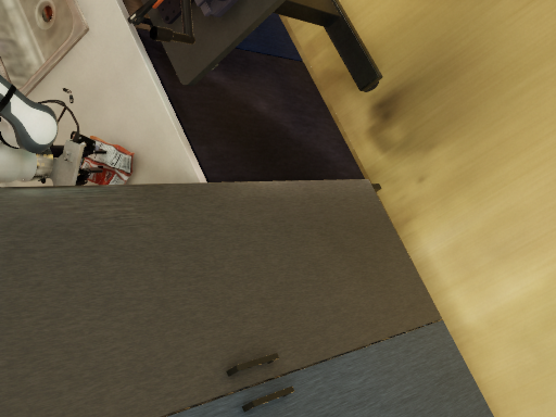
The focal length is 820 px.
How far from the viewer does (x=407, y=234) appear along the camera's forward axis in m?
2.520

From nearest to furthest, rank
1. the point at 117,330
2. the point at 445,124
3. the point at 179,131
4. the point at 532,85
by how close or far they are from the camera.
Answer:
the point at 117,330 → the point at 179,131 → the point at 532,85 → the point at 445,124

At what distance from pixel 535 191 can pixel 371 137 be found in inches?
21.33

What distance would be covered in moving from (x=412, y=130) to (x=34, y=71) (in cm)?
111.9

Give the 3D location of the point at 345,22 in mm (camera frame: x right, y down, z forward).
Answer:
(207, -568, 2516)

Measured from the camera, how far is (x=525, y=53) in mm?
2294

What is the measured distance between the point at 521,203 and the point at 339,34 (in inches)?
29.59

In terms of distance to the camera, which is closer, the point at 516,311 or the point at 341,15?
the point at 516,311

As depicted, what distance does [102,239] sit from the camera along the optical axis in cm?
152.4

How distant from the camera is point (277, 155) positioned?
7.128 ft

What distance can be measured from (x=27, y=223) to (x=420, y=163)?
1.385 meters

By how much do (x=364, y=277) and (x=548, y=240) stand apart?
1.782ft

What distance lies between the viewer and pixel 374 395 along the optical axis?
6.245 ft

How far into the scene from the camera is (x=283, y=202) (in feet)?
6.742

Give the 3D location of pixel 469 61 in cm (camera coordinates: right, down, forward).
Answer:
(55.5, -42.6, 238.7)

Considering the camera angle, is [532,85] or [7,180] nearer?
[7,180]

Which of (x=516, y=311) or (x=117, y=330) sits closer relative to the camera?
(x=117, y=330)

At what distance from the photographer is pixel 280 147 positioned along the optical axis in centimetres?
220.9

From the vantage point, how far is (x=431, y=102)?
2460 millimetres

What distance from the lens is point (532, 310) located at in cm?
230.6

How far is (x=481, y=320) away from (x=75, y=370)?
140.9cm

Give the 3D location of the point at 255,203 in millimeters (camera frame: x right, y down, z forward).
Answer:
(-53, -12, 1960)

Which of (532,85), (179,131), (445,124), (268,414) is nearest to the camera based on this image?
(268,414)
